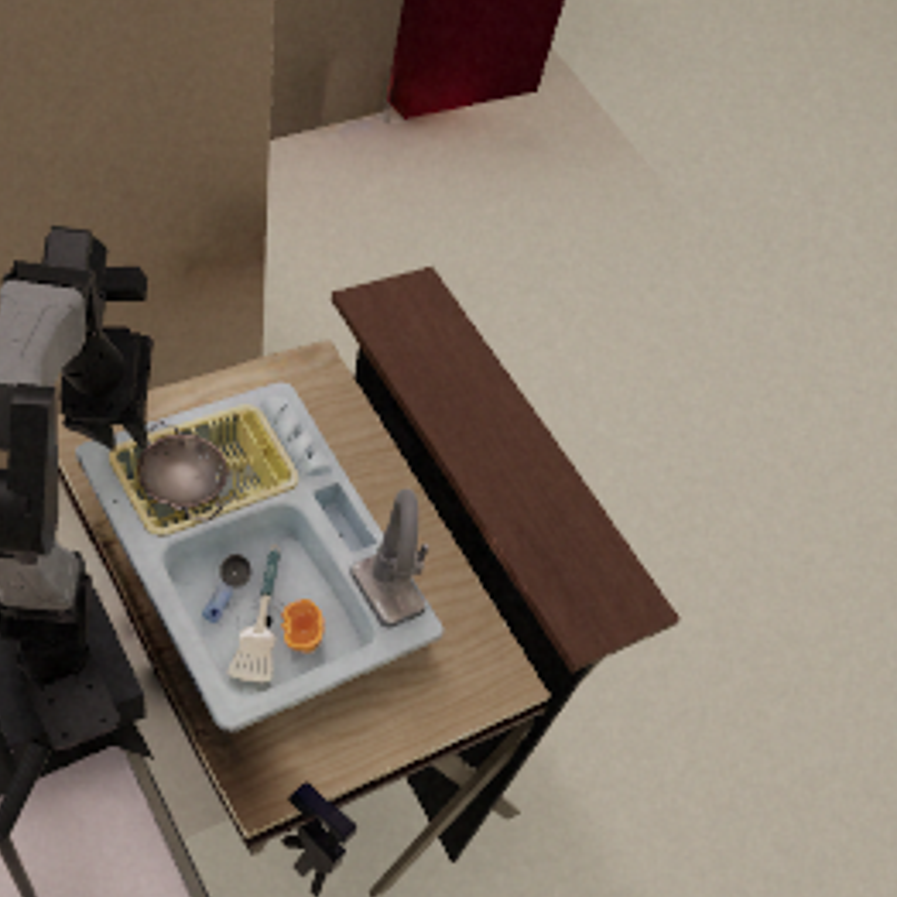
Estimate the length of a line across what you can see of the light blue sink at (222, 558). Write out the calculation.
Actual size ~ 26.8 cm
Endpoints: (147, 593), (359, 496)
Size in pixels = sqrt((359 - 147)**2 + (593 - 496)**2) = 233 px
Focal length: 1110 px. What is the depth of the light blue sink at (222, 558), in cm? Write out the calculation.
Distance from the camera = focal length * actual size / size in pixels = 1110 * 26.8 / 233 = 127.7 cm
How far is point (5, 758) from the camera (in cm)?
116.8
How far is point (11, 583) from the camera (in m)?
0.93
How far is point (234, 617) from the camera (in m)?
1.26
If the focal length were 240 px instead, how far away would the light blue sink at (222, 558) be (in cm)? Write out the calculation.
Distance from the camera = focal length * actual size / size in pixels = 240 * 26.8 / 233 = 27.6 cm
